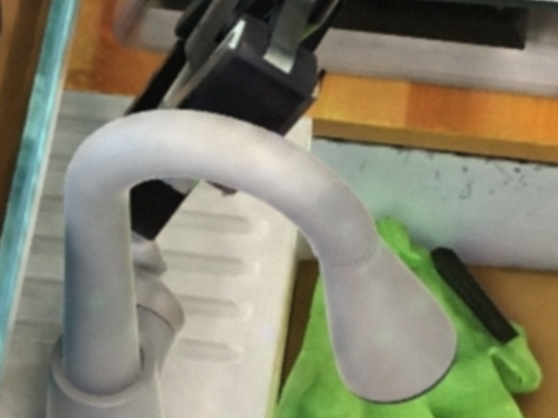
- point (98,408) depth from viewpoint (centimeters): 105
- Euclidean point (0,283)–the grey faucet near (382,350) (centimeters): 12
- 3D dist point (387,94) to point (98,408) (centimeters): 22
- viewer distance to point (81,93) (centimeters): 122
